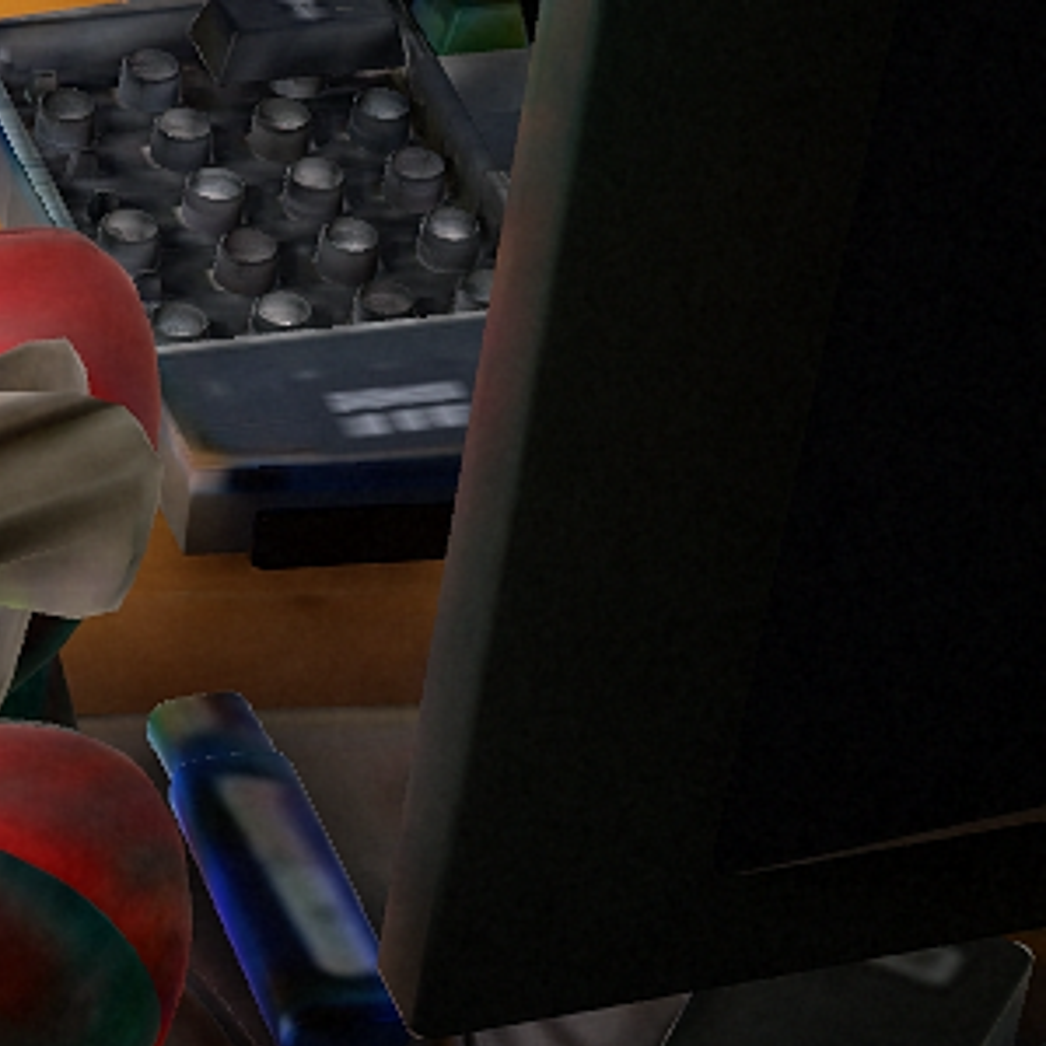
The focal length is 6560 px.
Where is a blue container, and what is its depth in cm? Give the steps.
Location: (320, 1023)
Edge pixels: (216, 905), (335, 853)
Apparent size = √((335 - 216)² + (905 - 853)²) = 130 px
Actual size ≈ 2.1 cm
Distance from the camera = focal length · actual size / apparent size = 6560 · 2.1 / 130 = 106.0 cm
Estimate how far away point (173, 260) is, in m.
1.16
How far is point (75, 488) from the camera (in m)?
0.65
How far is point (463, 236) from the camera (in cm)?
117.2
